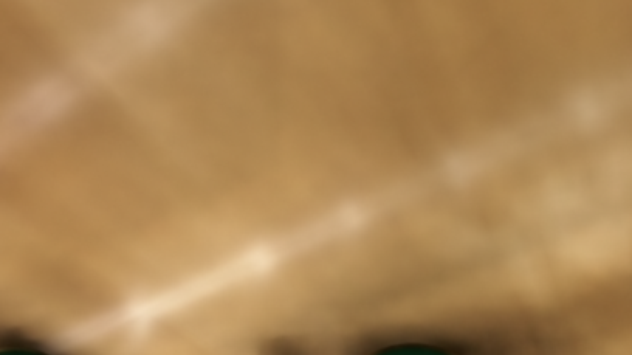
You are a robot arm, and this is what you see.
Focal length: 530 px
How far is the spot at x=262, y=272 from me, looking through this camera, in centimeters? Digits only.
8.4
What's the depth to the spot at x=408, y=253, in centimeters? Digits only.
7.8
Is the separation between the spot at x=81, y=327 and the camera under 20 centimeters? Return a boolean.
True
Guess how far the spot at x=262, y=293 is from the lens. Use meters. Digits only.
0.088
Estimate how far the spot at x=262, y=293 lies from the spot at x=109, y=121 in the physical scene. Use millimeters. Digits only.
36
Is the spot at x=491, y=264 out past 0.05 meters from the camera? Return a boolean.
True
